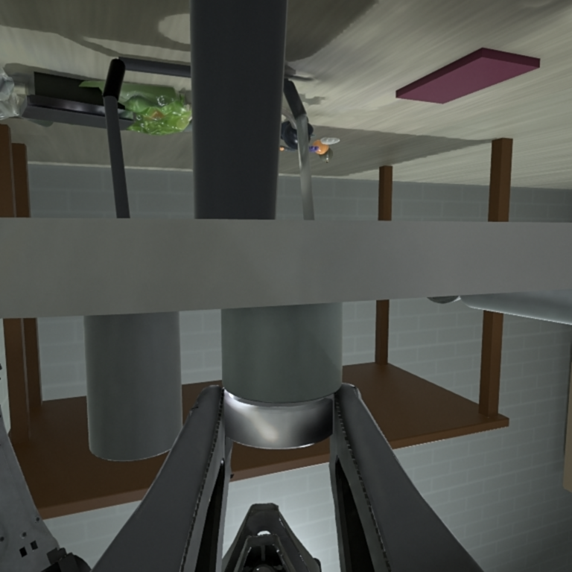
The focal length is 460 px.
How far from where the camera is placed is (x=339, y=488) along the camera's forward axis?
94mm

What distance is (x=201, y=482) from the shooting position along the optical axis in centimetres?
7.4

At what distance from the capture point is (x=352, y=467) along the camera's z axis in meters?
0.08

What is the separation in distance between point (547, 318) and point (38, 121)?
0.91 meters

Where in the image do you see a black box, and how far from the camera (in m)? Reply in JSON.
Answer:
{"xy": [30, 111], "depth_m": 0.674}

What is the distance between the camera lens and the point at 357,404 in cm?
9.4

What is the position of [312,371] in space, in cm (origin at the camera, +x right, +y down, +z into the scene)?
(0.5, 1.6, 8.9)

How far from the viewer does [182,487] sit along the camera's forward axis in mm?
72

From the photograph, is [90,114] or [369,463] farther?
[90,114]

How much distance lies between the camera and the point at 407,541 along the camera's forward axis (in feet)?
0.21

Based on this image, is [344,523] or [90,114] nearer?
[344,523]

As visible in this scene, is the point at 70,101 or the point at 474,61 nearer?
the point at 474,61

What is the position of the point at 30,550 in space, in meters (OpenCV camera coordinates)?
(-0.233, 0.241, 0.423)

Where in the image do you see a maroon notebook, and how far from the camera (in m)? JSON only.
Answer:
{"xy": [462, 83], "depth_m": 0.681}

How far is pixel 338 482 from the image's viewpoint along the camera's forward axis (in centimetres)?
9.4

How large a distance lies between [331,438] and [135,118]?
2.413 feet

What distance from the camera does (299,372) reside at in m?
0.09

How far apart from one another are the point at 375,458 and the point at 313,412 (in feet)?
0.06

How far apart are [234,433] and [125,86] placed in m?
0.74
